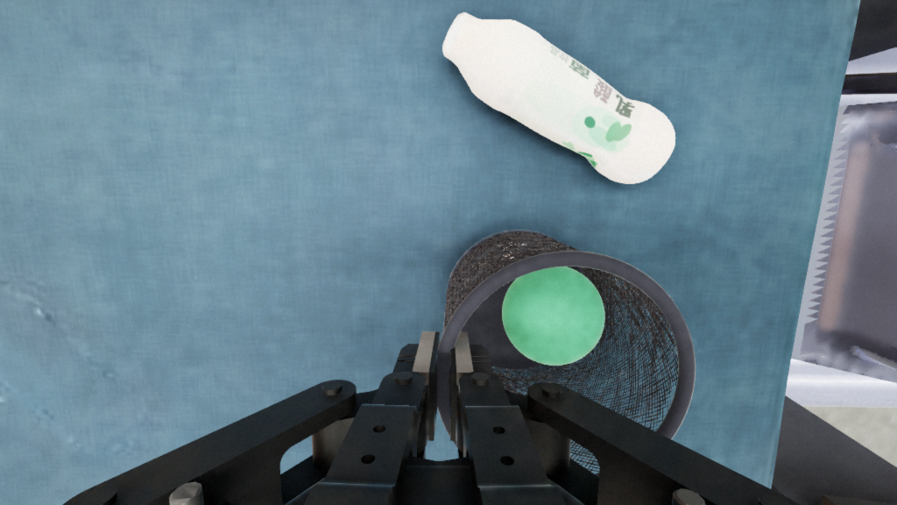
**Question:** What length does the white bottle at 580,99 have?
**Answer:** 4.4 inches

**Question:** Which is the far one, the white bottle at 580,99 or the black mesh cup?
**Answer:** the white bottle

